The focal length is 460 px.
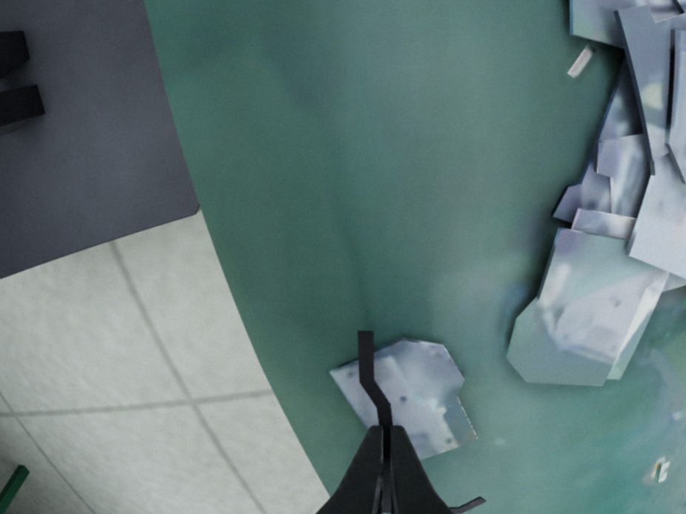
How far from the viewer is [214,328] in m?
1.031

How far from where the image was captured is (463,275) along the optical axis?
11.9 cm

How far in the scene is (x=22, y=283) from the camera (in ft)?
3.405

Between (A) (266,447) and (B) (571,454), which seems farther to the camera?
(A) (266,447)

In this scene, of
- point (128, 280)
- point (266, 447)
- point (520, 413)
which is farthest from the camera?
point (266, 447)

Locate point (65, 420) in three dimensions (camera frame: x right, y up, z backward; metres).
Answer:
(-0.915, -0.524, -1.248)

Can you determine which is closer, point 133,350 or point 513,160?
point 513,160

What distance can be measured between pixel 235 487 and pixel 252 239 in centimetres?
140.7

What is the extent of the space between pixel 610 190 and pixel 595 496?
141 mm

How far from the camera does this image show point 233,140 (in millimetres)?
108

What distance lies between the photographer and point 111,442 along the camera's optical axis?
1262 mm

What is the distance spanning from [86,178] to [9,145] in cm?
17.7

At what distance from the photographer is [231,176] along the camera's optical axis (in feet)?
0.368

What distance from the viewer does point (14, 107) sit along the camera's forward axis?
0.527 metres

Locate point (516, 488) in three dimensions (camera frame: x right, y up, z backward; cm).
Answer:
(6.7, -9.2, -15.6)

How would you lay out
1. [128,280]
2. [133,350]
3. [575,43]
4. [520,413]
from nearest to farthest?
[575,43] < [520,413] < [128,280] < [133,350]

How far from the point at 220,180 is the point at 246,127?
15mm

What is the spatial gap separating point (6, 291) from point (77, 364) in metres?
0.293

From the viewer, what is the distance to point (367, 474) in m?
0.086

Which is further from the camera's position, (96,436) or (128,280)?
(96,436)

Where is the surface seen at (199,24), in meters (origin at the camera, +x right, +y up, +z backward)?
(-0.035, 0.055, -0.097)

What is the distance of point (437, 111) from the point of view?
10.2 cm

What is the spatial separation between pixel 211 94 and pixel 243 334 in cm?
97.3
